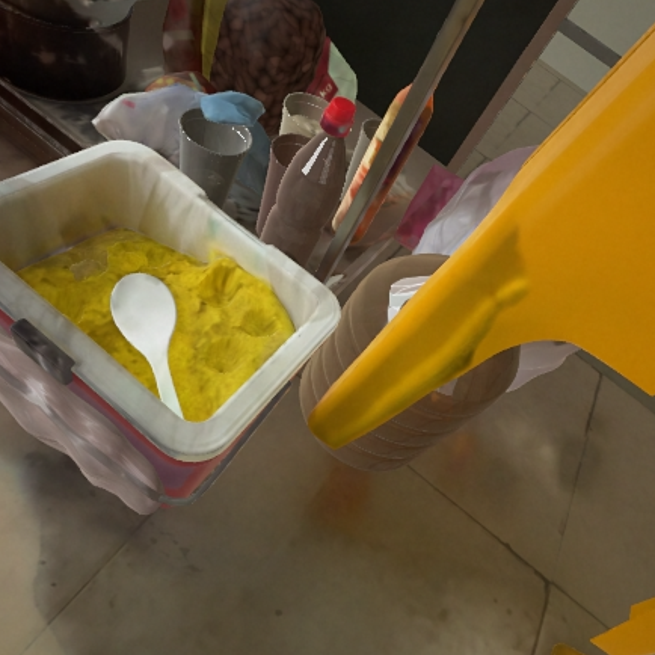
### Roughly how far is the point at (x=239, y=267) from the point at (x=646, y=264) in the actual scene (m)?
Approximately 0.414 meters.

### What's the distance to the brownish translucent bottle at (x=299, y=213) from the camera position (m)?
Approximately 0.600 meters.

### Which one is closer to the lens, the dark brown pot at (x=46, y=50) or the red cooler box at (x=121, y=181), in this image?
The red cooler box.

